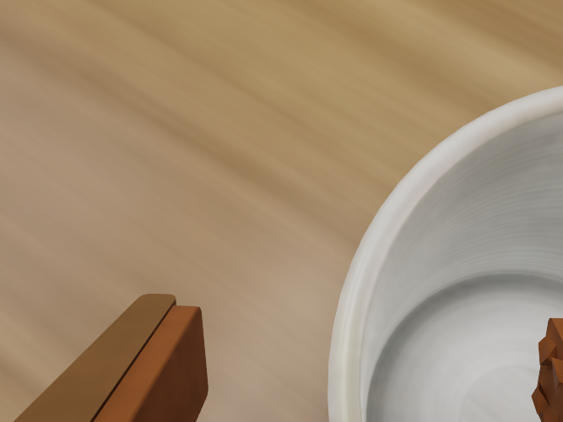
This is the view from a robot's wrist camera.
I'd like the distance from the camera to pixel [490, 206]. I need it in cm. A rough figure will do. Approximately 11 cm
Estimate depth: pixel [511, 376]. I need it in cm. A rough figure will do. Approximately 15 cm
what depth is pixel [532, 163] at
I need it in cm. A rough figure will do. Approximately 9 cm
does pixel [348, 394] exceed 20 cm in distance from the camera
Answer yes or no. No
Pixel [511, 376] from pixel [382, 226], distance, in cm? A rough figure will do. Approximately 10 cm
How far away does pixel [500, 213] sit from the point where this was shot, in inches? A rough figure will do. Approximately 4 in
